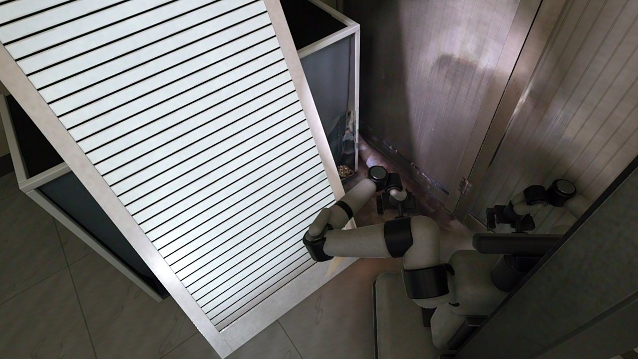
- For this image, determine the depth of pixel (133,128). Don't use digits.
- Thirty-six inches.
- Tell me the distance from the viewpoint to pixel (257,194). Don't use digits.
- Forty-five inches.
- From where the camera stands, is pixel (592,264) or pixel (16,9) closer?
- Pixel (592,264).
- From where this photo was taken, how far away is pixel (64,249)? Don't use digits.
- Sixty-four inches.
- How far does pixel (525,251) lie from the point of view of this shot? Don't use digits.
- Twenty-six inches.
